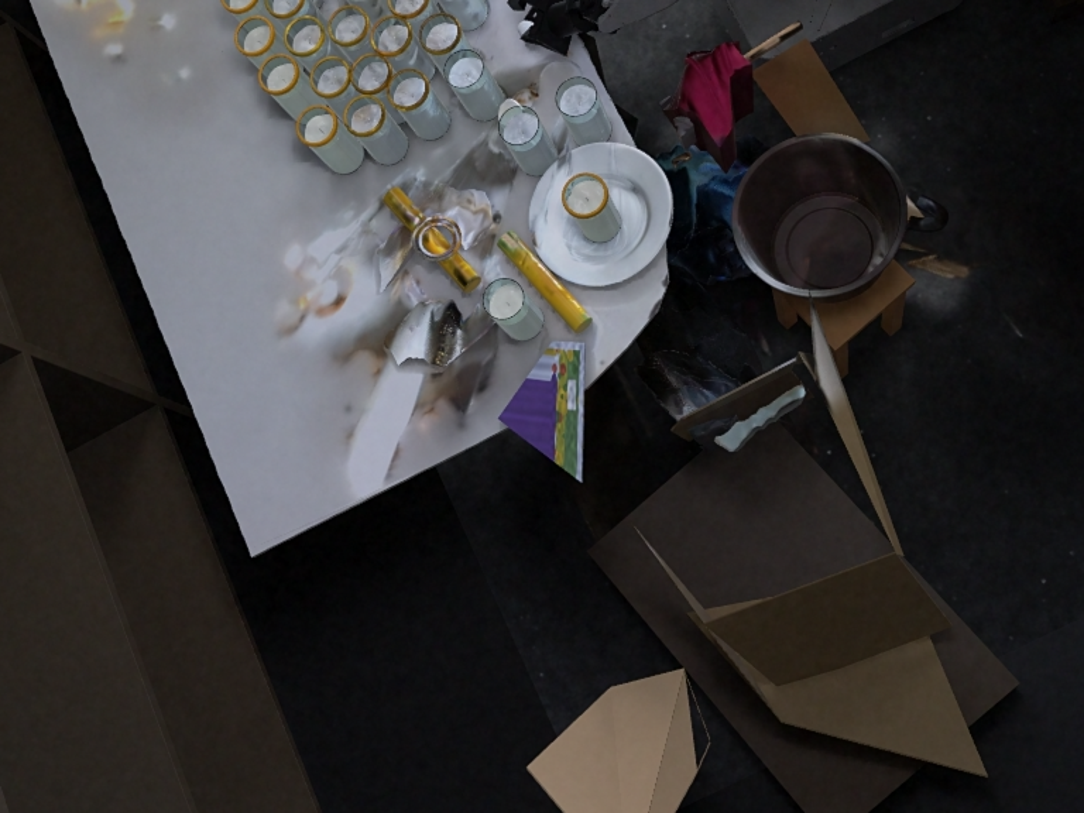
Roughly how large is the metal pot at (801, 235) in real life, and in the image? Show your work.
Real size ≈ 31.3 cm
Edge pixels: (742, 176), (896, 253)
Size in the image = sqrt((896 - 742)^2 + (253 - 176)^2) = 172 px
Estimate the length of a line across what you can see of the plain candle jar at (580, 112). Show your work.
Real size ≈ 7.0 cm
Edge pixels: (564, 121), (602, 103)
Size in the image = sqrt((602 - 564)^2 + (121 - 103)^2) = 42 px
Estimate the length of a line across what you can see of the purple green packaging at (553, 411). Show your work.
Real size ≈ 13.2 cm
Edge pixels: (504, 410), (584, 412)
Size in the image = sqrt((584 - 504)^2 + (412 - 410)^2) = 80 px
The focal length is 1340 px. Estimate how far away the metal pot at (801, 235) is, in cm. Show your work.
Distance from the camera = focal length * real size / size in the image = 1340 * 31.3 / 172 = 243.8 cm
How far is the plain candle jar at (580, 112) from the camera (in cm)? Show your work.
Distance from the camera = focal length * real size / size in the image = 1340 * 7.0 / 42 = 223.3 cm
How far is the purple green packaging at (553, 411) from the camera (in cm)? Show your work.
Distance from the camera = focal length * real size / size in the image = 1340 * 13.2 / 80 = 221.1 cm
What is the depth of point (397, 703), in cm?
297.6
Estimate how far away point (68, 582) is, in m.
2.353
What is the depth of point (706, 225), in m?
2.922
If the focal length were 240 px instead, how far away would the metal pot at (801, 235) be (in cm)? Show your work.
Distance from the camera = focal length * real size / size in the image = 240 * 31.3 / 172 = 43.7 cm
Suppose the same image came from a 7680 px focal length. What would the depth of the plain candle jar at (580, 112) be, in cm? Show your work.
Distance from the camera = focal length * real size / size in the image = 7680 * 7.0 / 42 = 1280.0 cm
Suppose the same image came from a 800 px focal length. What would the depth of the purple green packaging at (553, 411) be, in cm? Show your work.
Distance from the camera = focal length * real size / size in the image = 800 * 13.2 / 80 = 132.0 cm
